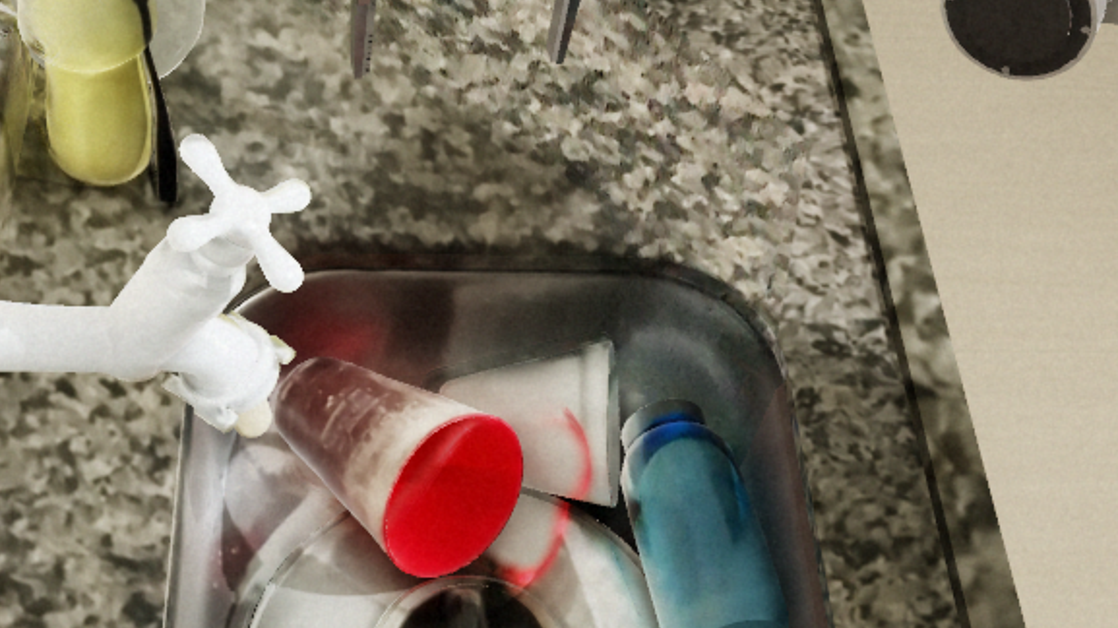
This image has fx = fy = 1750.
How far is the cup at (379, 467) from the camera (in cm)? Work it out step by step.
Actual size ≈ 13.8 cm
Endpoints: (277, 428), (510, 517)
Apparent size = sqrt((510 - 277)^2 + (517 - 428)^2) = 249 px
Distance = focal length * actual size / apparent size = 1750 * 13.8 / 249 = 97.0 cm
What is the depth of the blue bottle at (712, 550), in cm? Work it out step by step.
Actual size ≈ 6.6 cm
Endpoints: (643, 571), (764, 536)
Apparent size = sqrt((764 - 643)^2 + (571 - 536)^2) = 126 px
Distance = focal length * actual size / apparent size = 1750 * 6.6 / 126 = 91.7 cm
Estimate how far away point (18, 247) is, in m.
0.90
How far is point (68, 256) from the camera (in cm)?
90.0
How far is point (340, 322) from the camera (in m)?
0.96
